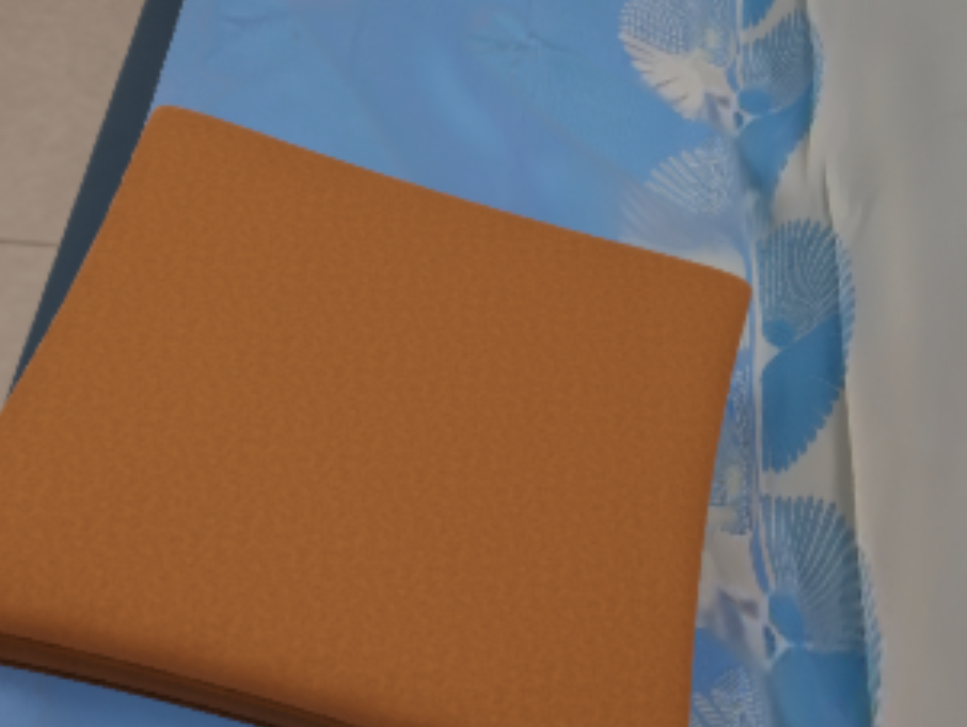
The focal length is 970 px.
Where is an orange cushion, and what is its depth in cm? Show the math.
Location: (292, 517)
Edge pixels: (32, 361), (700, 557)
Size in the image = sqrt((700 - 32)**2 + (557 - 361)**2) = 696 px
Physical size ~ 44.9 cm
Distance from the camera = focal length * physical size / size in the image = 970 * 44.9 / 696 = 62.6 cm
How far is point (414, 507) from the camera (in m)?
0.61
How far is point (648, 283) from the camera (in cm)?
71.7
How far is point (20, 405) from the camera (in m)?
0.61
